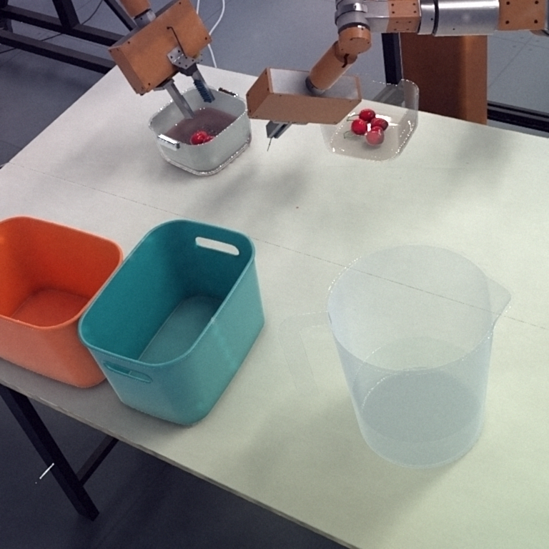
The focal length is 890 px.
(1) Give me the range from the camera to the translucent basin at (x=233, y=141). [centimetres] Number only.
Solution: 157
(2) Where along the depth axis is the clear tall container at (x=401, y=361), counting from the camera, in centimetres? Number only.
Solution: 115
(3) What distance is pixel (x=189, y=369) from the camera at, in centimetres? Number only.
Solution: 113
(4) How far into the scene is the teal basket at (x=169, y=357), counting from the camera, in centimetres? Number only.
Solution: 130
(5) Quick check: how far is the clear tall container at (x=401, y=361) from the teal basket at (x=169, y=357), in centimetres? Number only.
Solution: 35
(6) Tell me the distance from the viewpoint to pixel (x=132, y=317). [centimetres] Number only.
Solution: 128
(7) Pixel (x=470, y=107) is how far from the camera, in centimetres? Number only.
Solution: 187
